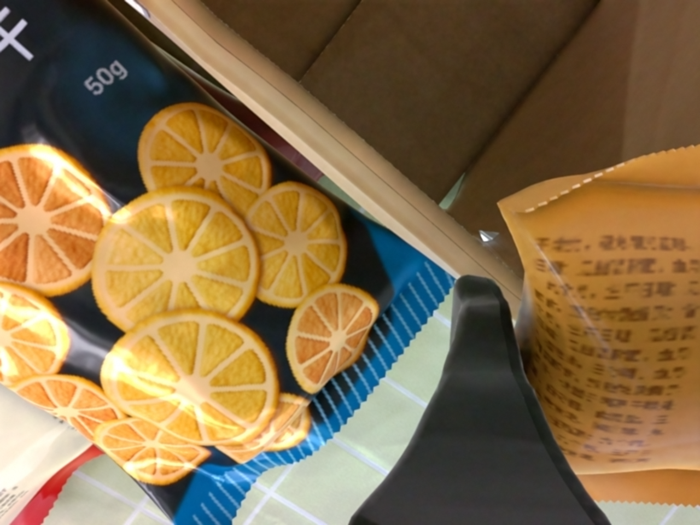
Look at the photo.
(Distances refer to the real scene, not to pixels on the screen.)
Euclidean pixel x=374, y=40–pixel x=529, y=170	9 cm
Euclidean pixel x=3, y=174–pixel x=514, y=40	21 cm
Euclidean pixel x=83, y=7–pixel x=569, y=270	19 cm
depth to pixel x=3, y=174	22 cm
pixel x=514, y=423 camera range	8 cm
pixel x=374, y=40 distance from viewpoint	31 cm
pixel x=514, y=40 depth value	32 cm
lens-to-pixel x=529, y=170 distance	27 cm
